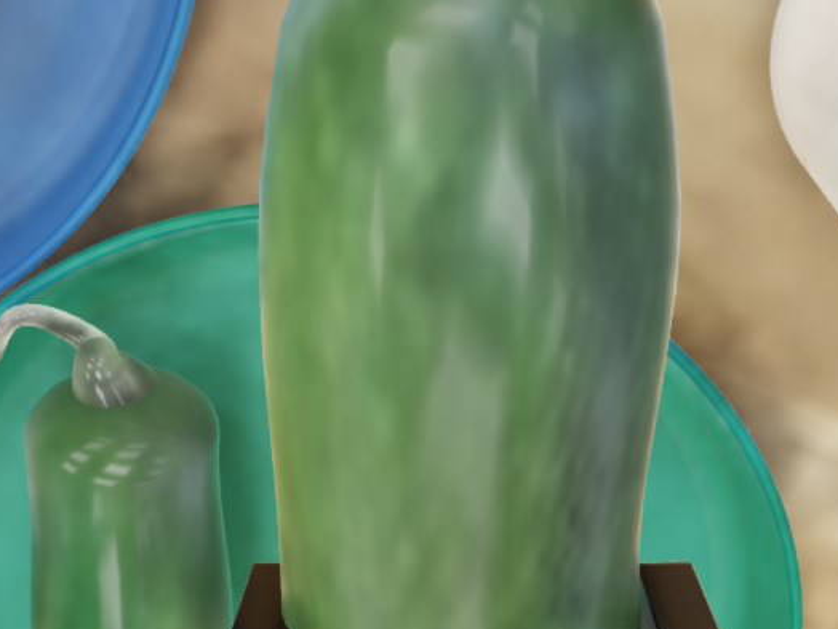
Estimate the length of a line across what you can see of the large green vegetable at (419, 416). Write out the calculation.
True size ≈ 3.8 cm
Opposite edges: (268, 416), (657, 416)
Size in pixels = 657 − 268 = 389 px
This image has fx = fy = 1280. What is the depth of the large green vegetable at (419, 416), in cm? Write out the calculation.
Distance from the camera = focal length × true size ÷ size in pixels = 1280 × 3.8 ÷ 389 = 12.5 cm
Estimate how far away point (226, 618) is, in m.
0.246
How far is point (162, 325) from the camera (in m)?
0.245
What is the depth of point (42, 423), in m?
0.219
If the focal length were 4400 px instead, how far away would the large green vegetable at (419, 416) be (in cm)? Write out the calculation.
Distance from the camera = focal length × true size ÷ size in pixels = 4400 × 3.8 ÷ 389 = 43.0 cm
